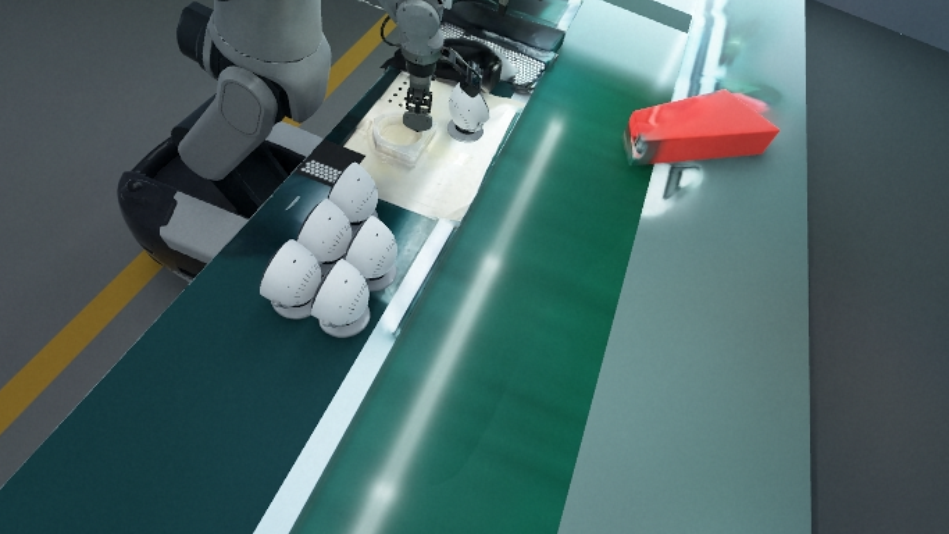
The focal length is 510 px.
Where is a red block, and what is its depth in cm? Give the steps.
Position in the image: (728, 130)
Opposite edges: (696, 96), (702, 159)
Apparent size = sqrt((702 - 696)^2 + (159 - 96)^2) = 63 px
True size ≈ 19.1 cm
Distance = focal length * true size / apparent size = 510 * 19.1 / 63 = 154.6 cm
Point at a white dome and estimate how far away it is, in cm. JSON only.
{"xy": [466, 127], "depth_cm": 130.2}
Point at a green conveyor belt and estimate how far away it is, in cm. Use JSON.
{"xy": [427, 481], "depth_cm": 87.6}
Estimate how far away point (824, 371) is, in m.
2.152
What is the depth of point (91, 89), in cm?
217.2
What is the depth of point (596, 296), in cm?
116.1
